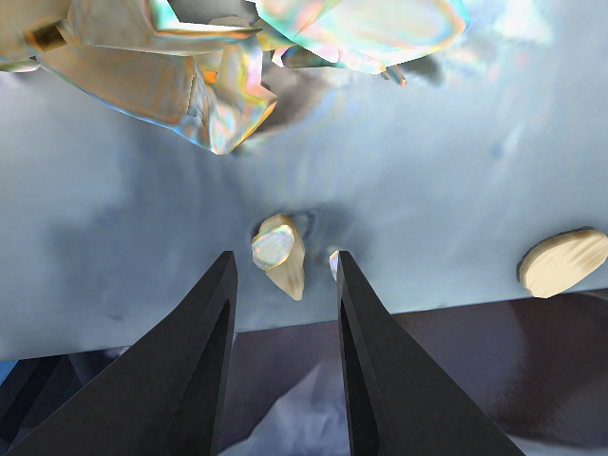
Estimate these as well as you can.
Given the gripper's current pointing direction, how far ahead of the fingertips is the point at <526, 336>? Report lengths in mm. Number only. 141
Would the tool's pointing direction hit within 30 mm of the point at <106, 173>? No
The point at <578, 451> — depth? Report lengths in mm. Number only. 288
